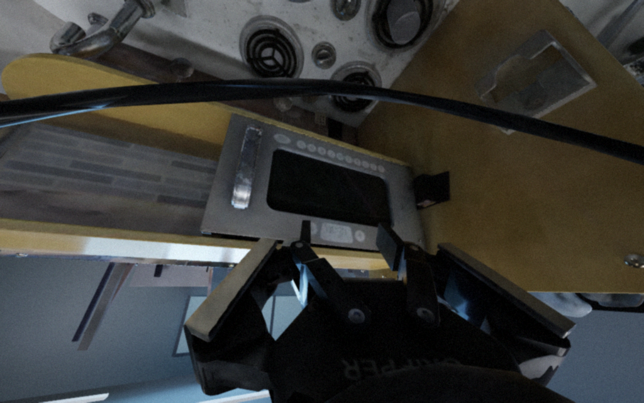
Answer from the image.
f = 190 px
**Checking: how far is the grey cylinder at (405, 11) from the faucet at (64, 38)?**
0.481 meters

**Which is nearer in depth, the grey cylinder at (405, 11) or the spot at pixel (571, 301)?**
the grey cylinder at (405, 11)

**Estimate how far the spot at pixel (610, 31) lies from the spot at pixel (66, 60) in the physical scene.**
1.536 meters

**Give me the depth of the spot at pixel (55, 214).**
0.251 meters

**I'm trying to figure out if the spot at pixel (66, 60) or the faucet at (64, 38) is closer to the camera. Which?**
the spot at pixel (66, 60)

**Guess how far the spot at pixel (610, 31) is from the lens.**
0.728 meters

